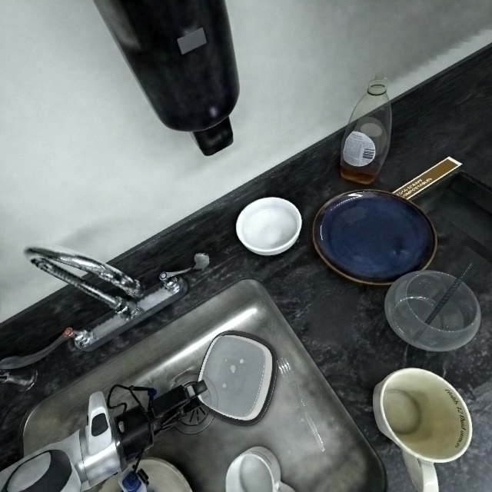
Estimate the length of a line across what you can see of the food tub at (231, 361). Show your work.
Real size ≈ 16.2 cm
Edges: (201, 365), (274, 390)
Size in pixels = √((274 − 201)² + (390 − 365)²) = 77 px
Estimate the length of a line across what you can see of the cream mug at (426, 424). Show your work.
Real size ≈ 9.1 cm
Edges: (396, 443), (464, 401)
Size in pixels = √((464 − 396)² + (443 − 401)²) = 80 px
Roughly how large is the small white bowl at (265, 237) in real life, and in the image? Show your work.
Real size ≈ 13.5 cm
Edges: (236, 226), (301, 226)
Size in pixels = 301 − 236 = 65 px
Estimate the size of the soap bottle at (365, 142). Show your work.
Real size ≈ 19.6 cm
Edges: (353, 181), (382, 93)
Size in pixels = √((382 − 353)² + (181 − 93)²) = 93 px
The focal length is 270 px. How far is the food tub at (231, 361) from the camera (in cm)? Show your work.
Distance = focal length × real size / size in pixels = 270 × 16.2 / 77 = 56.8 cm
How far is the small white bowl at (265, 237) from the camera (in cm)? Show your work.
Distance = focal length × real size / size in pixels = 270 × 13.5 / 65 = 56.1 cm
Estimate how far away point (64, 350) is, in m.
0.556
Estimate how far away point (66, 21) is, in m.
0.269
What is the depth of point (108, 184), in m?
0.411
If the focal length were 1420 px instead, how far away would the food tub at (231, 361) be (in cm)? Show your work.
Distance = focal length × real size / size in pixels = 1420 × 16.2 / 77 = 298.8 cm
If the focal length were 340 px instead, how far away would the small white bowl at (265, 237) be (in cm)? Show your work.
Distance = focal length × real size / size in pixels = 340 × 13.5 / 65 = 70.6 cm
